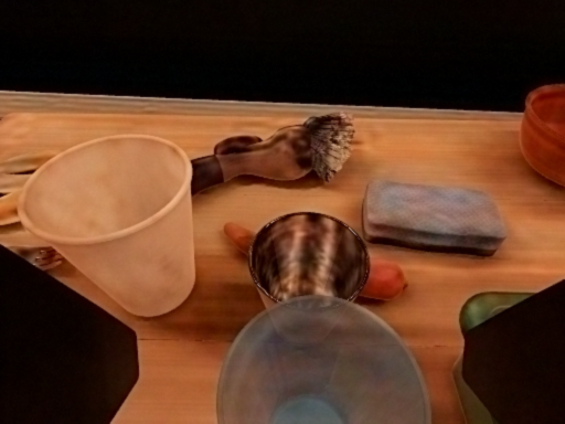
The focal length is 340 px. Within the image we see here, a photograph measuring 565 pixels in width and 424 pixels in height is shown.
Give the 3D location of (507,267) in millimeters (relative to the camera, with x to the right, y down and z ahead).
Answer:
(187, 46, 284)

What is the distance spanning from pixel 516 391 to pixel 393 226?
0.748ft

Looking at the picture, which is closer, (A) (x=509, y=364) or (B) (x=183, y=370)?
(A) (x=509, y=364)

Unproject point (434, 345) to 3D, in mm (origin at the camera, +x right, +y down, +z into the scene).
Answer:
(106, 93, 239)

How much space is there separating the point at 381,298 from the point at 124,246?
17.9 centimetres

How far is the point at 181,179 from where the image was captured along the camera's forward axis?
8.86 inches

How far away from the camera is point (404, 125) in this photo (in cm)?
43.3

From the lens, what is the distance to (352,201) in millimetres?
338

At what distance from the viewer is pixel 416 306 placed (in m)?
0.260

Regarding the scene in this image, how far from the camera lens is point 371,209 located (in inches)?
11.58

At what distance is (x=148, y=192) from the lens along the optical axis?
0.250 metres

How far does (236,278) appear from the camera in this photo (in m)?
0.276

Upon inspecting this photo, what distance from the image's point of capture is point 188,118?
442 mm

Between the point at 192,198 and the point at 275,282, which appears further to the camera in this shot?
the point at 192,198

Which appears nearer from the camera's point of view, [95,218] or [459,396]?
[459,396]

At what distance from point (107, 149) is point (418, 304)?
0.248 metres

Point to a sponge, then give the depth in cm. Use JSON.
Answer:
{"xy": [438, 222], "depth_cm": 28.3}

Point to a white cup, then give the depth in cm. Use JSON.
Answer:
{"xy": [148, 247], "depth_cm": 18.6}
